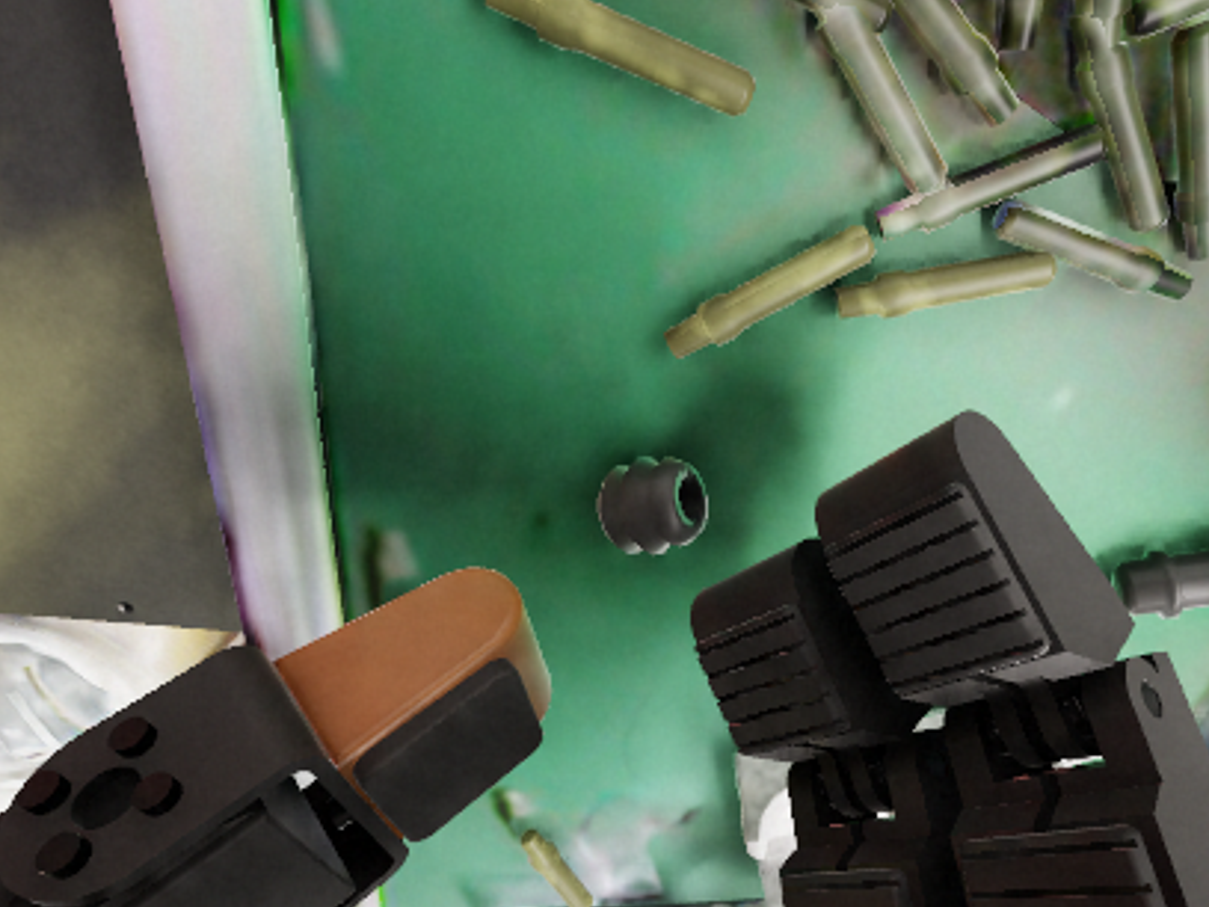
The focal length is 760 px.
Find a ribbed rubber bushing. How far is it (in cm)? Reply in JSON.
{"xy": [665, 517], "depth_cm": 11.7}
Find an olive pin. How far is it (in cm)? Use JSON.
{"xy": [931, 291], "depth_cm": 11.0}
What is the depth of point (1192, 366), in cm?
12.6
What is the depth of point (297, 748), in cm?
8.2
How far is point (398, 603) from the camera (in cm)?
10.0
